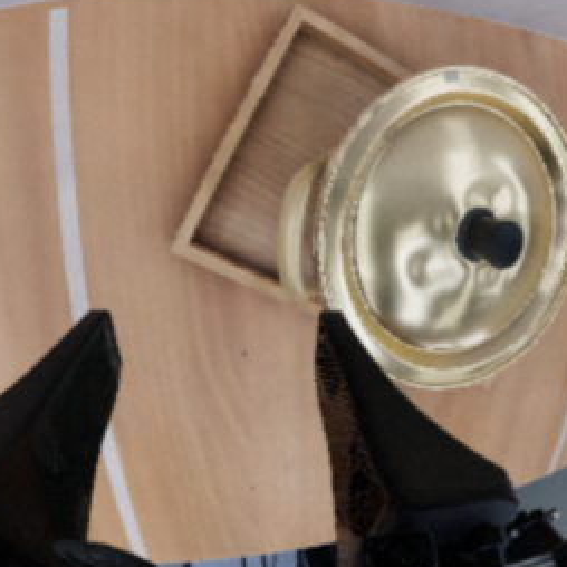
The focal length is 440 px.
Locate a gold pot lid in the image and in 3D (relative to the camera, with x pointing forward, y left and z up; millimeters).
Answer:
[411,275], at (206, -62, 3)

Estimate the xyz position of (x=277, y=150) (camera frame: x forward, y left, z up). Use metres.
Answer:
(0.249, 0.003, 0.077)

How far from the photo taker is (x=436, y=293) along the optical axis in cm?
21.0

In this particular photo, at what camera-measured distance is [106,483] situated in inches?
11.82

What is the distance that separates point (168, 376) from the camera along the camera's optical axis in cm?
28.5

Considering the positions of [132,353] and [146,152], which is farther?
[132,353]

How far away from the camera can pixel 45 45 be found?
0.690 ft

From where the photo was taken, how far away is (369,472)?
6.8 centimetres

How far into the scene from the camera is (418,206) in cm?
19.6

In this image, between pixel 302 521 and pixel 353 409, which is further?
pixel 302 521

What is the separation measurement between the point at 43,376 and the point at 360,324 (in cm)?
15.0

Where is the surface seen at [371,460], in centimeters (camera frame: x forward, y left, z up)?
(6.9, -1.5, -3.0)

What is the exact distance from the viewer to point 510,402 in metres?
0.363

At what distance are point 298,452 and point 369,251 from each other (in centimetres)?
19.1

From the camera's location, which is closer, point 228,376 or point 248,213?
point 248,213

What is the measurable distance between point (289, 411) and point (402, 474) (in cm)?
25.7

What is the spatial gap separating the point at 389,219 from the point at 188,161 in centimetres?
12.5

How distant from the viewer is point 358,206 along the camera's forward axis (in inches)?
7.81
